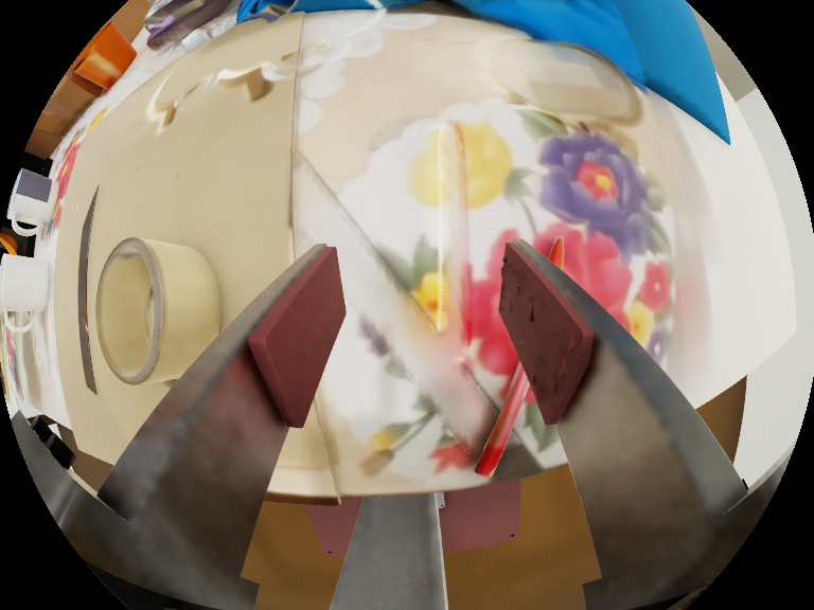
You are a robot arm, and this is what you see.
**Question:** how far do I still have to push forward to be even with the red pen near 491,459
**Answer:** Roughly 0.4 inches

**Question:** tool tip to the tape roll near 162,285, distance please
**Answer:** Roughly 5.3 inches

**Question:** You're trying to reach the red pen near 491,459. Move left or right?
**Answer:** Right

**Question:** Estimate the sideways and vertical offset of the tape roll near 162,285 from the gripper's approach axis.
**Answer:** Left: 5.2 inches, then down: 0.5 inches

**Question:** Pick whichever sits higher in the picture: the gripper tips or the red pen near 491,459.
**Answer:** The gripper tips

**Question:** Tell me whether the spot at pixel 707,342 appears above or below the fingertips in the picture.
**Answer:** Below

